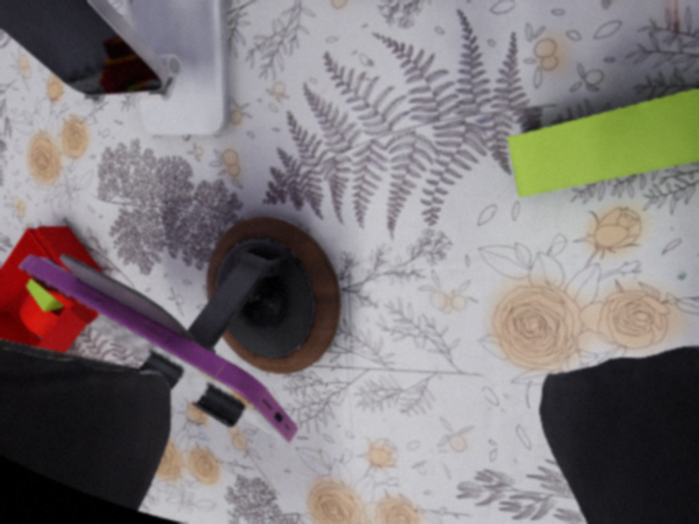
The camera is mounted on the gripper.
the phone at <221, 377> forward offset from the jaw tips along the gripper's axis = 0.073 m.
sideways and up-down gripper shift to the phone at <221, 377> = 0.049 m left, 0.060 m down.
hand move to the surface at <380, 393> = 0.016 m right, 0.130 m down, 0.150 m forward.
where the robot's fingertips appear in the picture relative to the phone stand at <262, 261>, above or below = Below.
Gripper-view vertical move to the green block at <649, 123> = Up.
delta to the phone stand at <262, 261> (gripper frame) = 0.048 m left, 0.060 m down, 0.175 m forward.
